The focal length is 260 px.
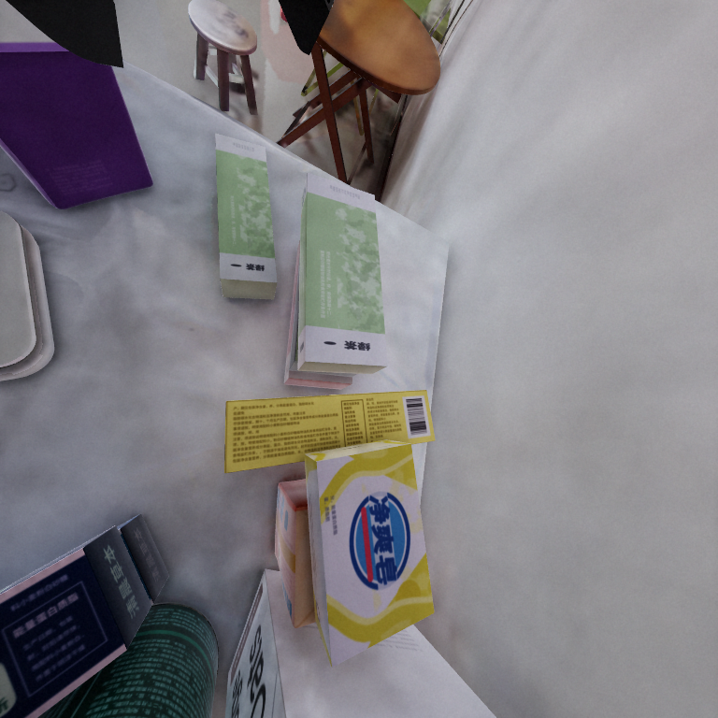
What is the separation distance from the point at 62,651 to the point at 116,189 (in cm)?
36.1

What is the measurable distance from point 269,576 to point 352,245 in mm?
305

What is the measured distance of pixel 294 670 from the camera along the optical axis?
136 millimetres

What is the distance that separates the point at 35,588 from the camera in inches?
5.18

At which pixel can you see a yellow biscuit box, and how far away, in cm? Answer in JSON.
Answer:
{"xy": [297, 432], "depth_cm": 17.1}

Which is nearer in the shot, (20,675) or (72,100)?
(20,675)

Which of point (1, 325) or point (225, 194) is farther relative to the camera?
point (225, 194)

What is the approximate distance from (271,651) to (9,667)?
12.0cm

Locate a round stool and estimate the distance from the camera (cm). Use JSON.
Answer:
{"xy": [221, 21], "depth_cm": 105.4}

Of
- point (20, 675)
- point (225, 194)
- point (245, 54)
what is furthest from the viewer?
point (245, 54)

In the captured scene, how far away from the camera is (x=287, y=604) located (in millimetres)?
162

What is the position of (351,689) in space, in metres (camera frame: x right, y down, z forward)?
(-0.004, 0.172, 0.135)

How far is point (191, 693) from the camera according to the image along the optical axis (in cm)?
15.1

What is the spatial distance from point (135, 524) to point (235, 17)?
1835 millimetres

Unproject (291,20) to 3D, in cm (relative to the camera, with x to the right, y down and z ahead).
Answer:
(-3.6, -18.2, 13.9)

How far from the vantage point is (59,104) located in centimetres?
19.2

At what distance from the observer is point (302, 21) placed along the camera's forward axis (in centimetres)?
13.5

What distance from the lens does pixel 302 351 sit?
0.206m

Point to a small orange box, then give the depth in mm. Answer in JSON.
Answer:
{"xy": [297, 603], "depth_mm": 152}

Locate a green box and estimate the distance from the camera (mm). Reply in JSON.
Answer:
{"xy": [338, 330], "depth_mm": 212}

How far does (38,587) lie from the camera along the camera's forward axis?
0.132m
